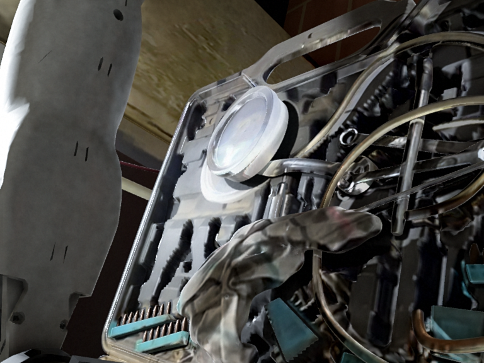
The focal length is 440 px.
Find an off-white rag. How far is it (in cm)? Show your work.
Pixel: (254, 263)
Edges: (198, 345), (329, 206)
Span in pixels = √((329 - 198)² + (345 - 206)²) = 191 px
True span ≈ 14.3 cm
Distance = focal length · true span / span in pixels = 440 · 14.3 / 191 = 32.9 cm
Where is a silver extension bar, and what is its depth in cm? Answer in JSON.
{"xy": [413, 134], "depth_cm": 31.3}
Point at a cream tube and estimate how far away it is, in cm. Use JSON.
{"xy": [414, 115], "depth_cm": 31.1}
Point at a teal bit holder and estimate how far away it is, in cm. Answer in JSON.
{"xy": [146, 348], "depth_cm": 43.8}
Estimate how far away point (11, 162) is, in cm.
27.2
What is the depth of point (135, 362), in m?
0.434
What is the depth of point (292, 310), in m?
0.340
